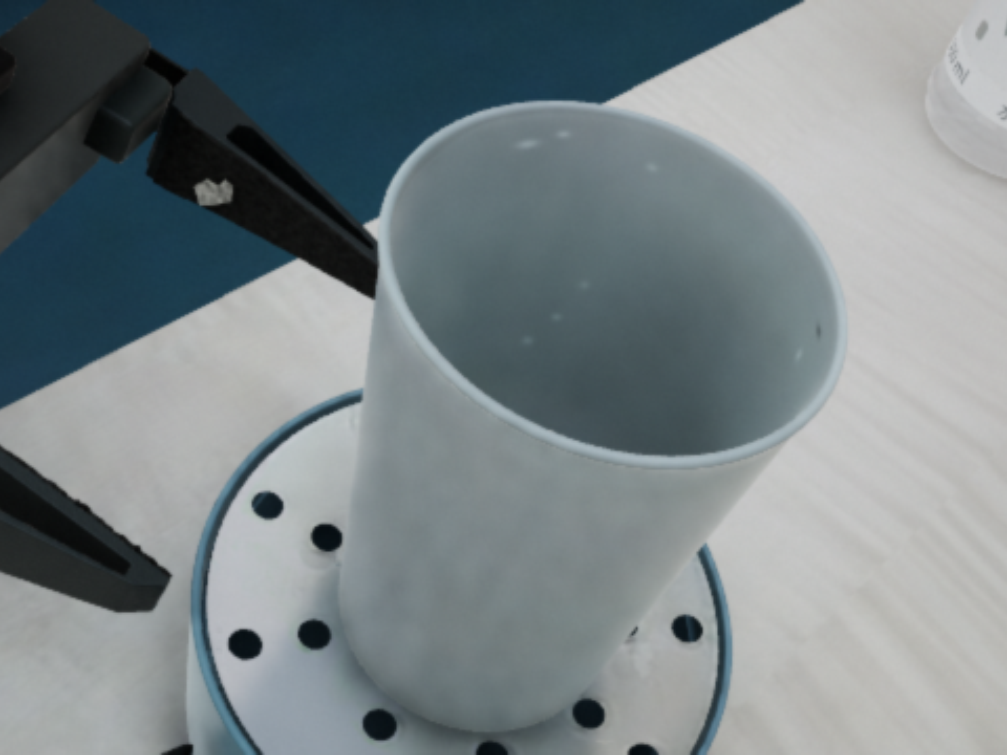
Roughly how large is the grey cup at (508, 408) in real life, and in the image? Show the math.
True size ≈ 11.5 cm
Opposite edges: (340, 609), (726, 151)
Apparent size = √((726 - 340)² + (609 - 151)²) = 599 px
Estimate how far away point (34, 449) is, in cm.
33.9
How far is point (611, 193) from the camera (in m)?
0.24
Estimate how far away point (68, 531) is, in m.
0.25
